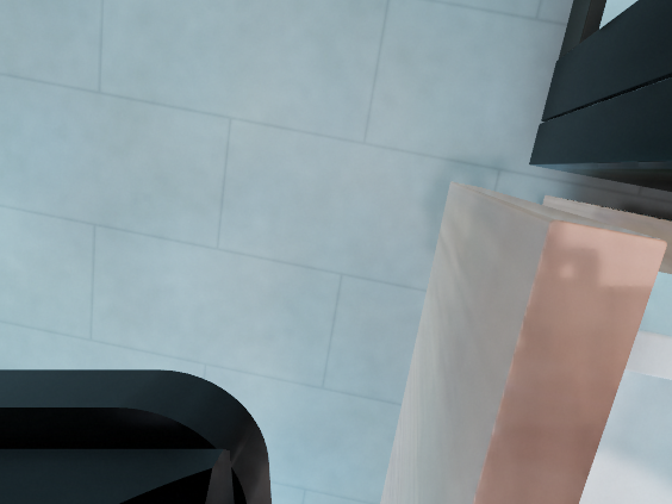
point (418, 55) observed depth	31.2 inches
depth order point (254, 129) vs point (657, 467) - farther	Point (254, 129)
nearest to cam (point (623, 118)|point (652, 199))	Point (623, 118)
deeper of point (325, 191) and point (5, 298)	Point (5, 298)
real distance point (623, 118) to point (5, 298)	55.1 inches
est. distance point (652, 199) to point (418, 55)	23.3 inches
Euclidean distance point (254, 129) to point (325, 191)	8.2 inches
